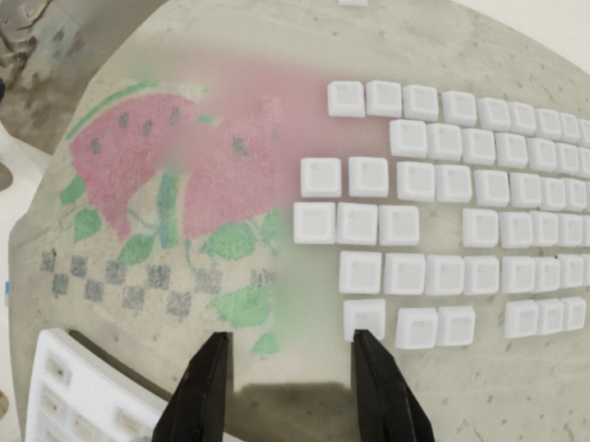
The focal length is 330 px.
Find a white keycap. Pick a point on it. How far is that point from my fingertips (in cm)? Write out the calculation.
Where the fingertips would meet: at (294, 334), depth ≈ 11.4 cm
White keycap: at (373, 315), depth ≈ 11.5 cm
Ahead = object depth - fingertip depth = 11.5 - 11.4 = 0.1 cm
Right of the fingertips ≈ 2.9 cm
Down from the fingertips ≈ -0.6 cm
Total distance = √(ahead² + right² + down²) = √(0.1² + 2.9² + (-0.6)²) = 3.0 cm
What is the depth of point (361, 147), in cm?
13.3
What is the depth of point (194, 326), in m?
0.123
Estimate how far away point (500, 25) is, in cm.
14.5
